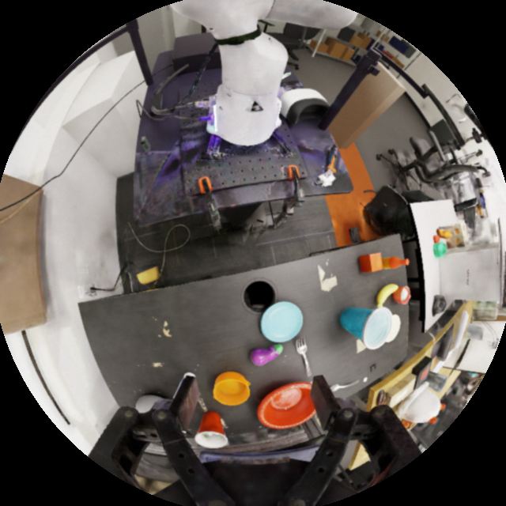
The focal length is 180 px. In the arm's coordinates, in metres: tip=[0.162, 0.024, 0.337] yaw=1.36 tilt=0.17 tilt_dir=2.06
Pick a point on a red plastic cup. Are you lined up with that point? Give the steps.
Red plastic cup: pixel (212, 423)
Going straight down, the gripper lands at: (237, 306)
Gap right in the picture: about -0.075 m
Gap up in the picture: about -0.310 m
Picture right, in the arm's axes = (cos(yaw), sin(yaw)) = (cos(1.36), sin(1.36)) = (0.209, 0.978)
Picture up, in the arm's axes = (-sin(yaw), cos(yaw)) = (-0.978, 0.209)
Move = gap right * picture right + gap up * picture up = -0.075 * (0.209, 0.978) + (-0.310) * (-0.978, 0.209) = (0.288, -0.138) m
Target = tip + move = (0.162, 0.024) + (0.288, -0.138) = (0.450, -0.114) m
Distance to move = sqrt(0.288^2 + (-0.138)^2) = 0.319 m
Lined up (within 0.02 m)? 0.319 >= 0.02, so no
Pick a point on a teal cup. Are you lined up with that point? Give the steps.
Teal cup: pixel (361, 322)
Going straight down, the gripper lands at: (237, 306)
Gap right in the picture: about 0.264 m
Gap up in the picture: about -0.040 m
Picture right, in the arm's axes = (cos(yaw), sin(yaw)) = (cos(1.36), sin(1.36)) = (0.209, 0.978)
Picture up, in the arm's axes = (-sin(yaw), cos(yaw)) = (-0.978, 0.209)
Move = gap right * picture right + gap up * picture up = 0.264 * (0.209, 0.978) + (-0.040) * (-0.978, 0.209) = (0.094, 0.250) m
Target = tip + move = (0.162, 0.024) + (0.094, 0.250) = (0.256, 0.274) m
Distance to move = sqrt(0.094^2 + 0.250^2) = 0.267 m
Lined up (within 0.02 m)? 0.267 >= 0.02, so no
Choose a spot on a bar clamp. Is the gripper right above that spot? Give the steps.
Bar clamp: pixel (205, 183)
Going straight down, the gripper lands at: (237, 306)
Gap right in the picture: about -0.074 m
Gap up in the picture: about 0.271 m
Picture right, in the arm's axes = (cos(yaw), sin(yaw)) = (cos(1.36), sin(1.36)) = (0.209, 0.978)
Picture up, in the arm's axes = (-sin(yaw), cos(yaw)) = (-0.978, 0.209)
Move = gap right * picture right + gap up * picture up = -0.074 * (0.209, 0.978) + 0.271 * (-0.978, 0.209) = (-0.281, -0.016) m
Target = tip + move = (0.162, 0.024) + (-0.281, -0.016) = (-0.119, 0.008) m
Distance to move = sqrt((-0.281)^2 + (-0.016)^2) = 0.281 m
Lined up (within 0.02 m)? 0.281 >= 0.02, so no
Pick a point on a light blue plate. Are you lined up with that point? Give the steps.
Light blue plate: pixel (283, 328)
Going straight down, the gripper lands at: (237, 306)
Gap right in the picture: about 0.107 m
Gap up in the picture: about -0.057 m
Picture right, in the arm's axes = (cos(yaw), sin(yaw)) = (cos(1.36), sin(1.36)) = (0.209, 0.978)
Picture up, in the arm's axes = (-sin(yaw), cos(yaw)) = (-0.978, 0.209)
Move = gap right * picture right + gap up * picture up = 0.107 * (0.209, 0.978) + (-0.057) * (-0.978, 0.209) = (0.078, 0.093) m
Target = tip + move = (0.162, 0.024) + (0.078, 0.093) = (0.240, 0.117) m
Distance to move = sqrt(0.078^2 + 0.093^2) = 0.121 m
Lined up (within 0.02 m)? 0.121 >= 0.02, so no
